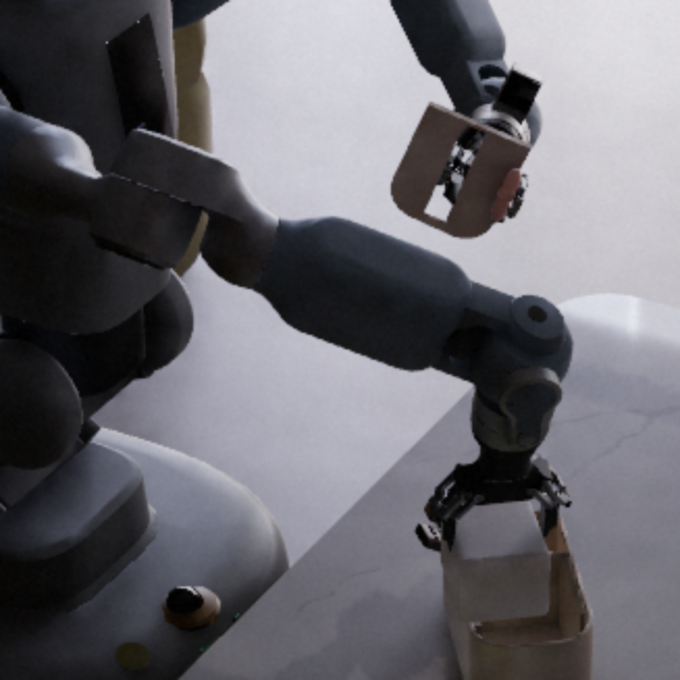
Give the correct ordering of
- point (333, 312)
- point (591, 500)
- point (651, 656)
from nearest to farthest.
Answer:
1. point (333, 312)
2. point (651, 656)
3. point (591, 500)

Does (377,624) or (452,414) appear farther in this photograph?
(452,414)

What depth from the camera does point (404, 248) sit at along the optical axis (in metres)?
3.10

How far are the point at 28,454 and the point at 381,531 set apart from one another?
39.4 centimetres

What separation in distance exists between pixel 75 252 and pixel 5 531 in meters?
0.42

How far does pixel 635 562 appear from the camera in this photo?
11.950 ft

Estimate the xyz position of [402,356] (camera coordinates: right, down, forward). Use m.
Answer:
(0.056, 0.015, 3.112)

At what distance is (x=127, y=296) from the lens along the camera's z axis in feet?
11.69

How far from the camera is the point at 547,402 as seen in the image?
10.178 ft

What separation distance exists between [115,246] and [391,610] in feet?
2.27

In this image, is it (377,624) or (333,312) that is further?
(377,624)

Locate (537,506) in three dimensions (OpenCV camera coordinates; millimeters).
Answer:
(214, 180, 3734)

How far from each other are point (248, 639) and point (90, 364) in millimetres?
336

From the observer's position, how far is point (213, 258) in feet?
10.09

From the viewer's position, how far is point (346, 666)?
350.2 centimetres

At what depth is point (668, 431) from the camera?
3851 mm

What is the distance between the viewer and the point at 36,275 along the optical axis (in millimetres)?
3532
